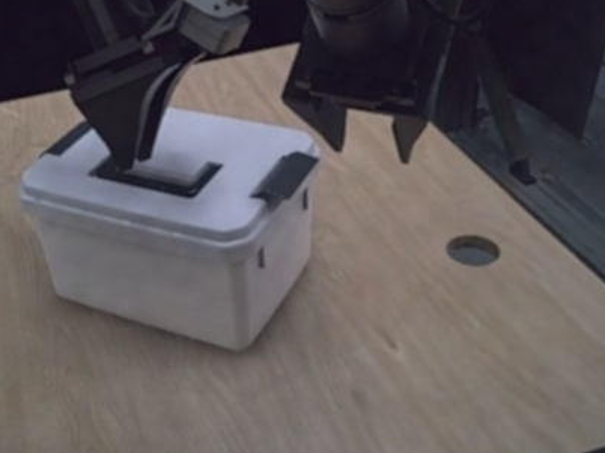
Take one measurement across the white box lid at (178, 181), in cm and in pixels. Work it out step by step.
Physical size ≈ 24.4 cm
Endpoints: (39, 156), (294, 203)
Size in the image = √((294 − 39)² + (203 − 156)²) = 259 px
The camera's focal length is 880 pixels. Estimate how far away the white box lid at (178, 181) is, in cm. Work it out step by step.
Distance = focal length × physical size / size in the image = 880 × 24.4 / 259 = 82.9 cm
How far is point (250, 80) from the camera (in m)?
1.235
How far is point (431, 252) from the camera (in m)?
0.879
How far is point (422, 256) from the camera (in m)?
0.875
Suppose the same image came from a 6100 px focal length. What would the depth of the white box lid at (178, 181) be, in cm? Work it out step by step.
Distance = focal length × physical size / size in the image = 6100 × 24.4 / 259 = 574.7 cm
